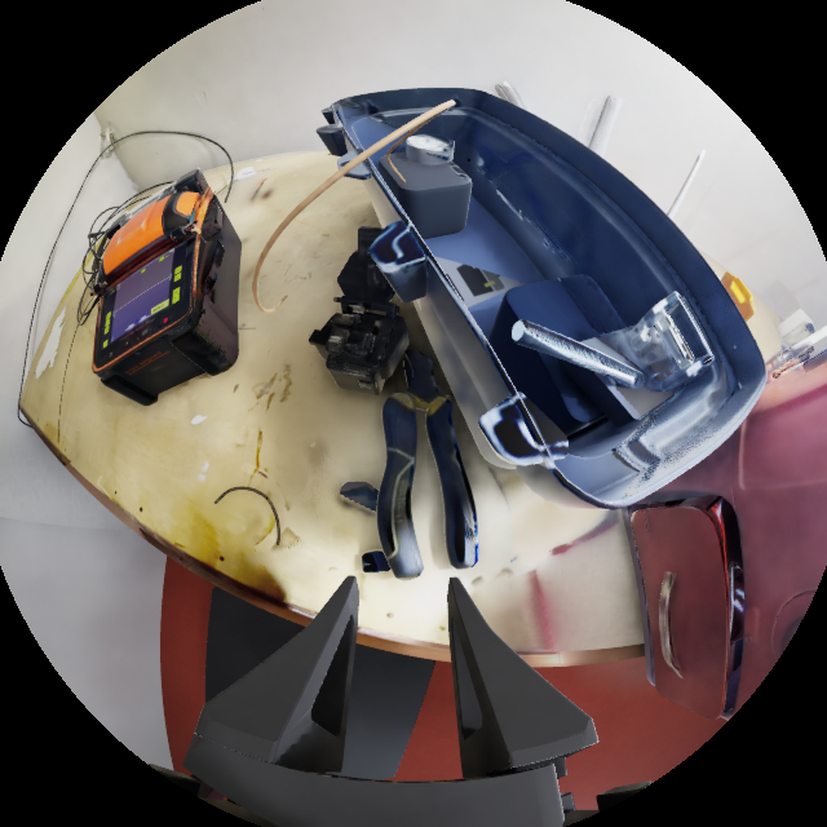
Sideways move to line up with the spot at (166,190), please. Answer in centimetres. Positive means right. Answer: -23.3
gap between jaw tips and the spot at (481,313), in centimetres? Answer: 21.6
Say which of the tape roll and the tan orange cord is closer to the gripper's fingertips. Answer: tan orange cord
Tell me whether the spot at (514,331) is left or right of the end effector. Answer: right
Forward gap along the tool axis between gripper tips and the spot at (514,331), in centimetres? Answer: 4.5
Report the depth value at the spot at (166,190). Answer in centimetres. Answer: 16.4
According to the camera on the gripper, do we move up or down to point at the spot at (514,331)? Answer: up
